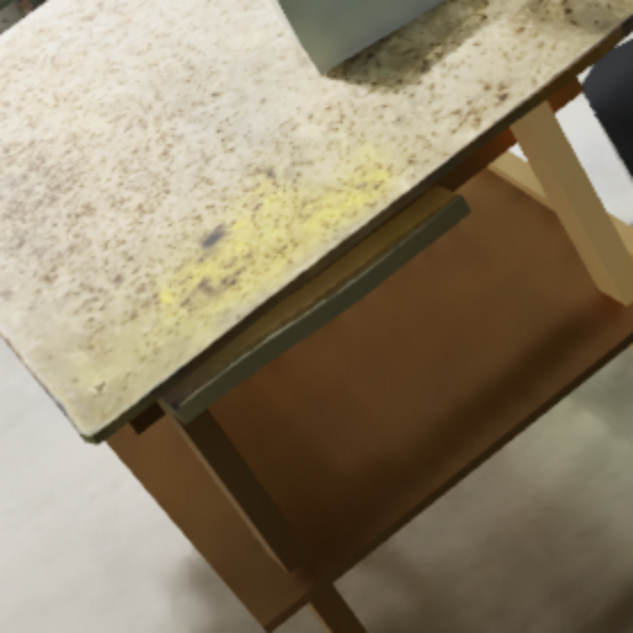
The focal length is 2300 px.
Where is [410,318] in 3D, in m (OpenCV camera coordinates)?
(0.145, 0.004, 3.570)

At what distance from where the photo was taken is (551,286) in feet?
11.339

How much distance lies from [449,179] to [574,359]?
331 mm

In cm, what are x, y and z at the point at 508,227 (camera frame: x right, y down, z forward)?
(30.3, -14.1, 362.1)

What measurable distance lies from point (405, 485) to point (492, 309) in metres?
0.351

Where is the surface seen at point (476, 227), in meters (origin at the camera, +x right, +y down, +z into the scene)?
(0.255, -0.142, 3.663)

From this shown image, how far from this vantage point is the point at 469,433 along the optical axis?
3.300m

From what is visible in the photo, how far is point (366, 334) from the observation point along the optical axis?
3594mm

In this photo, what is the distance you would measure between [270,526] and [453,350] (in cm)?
43.2

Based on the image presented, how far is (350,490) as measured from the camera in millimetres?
3335

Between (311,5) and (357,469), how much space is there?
681 millimetres

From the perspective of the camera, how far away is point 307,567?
3.256m

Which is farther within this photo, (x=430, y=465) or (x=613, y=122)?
(x=613, y=122)

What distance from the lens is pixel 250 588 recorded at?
3284 mm

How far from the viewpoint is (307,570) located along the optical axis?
325.3 centimetres

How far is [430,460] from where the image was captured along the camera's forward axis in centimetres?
329.7

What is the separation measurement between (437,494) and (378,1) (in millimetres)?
731

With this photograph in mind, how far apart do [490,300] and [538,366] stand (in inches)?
8.07

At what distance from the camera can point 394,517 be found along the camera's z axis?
324.5cm
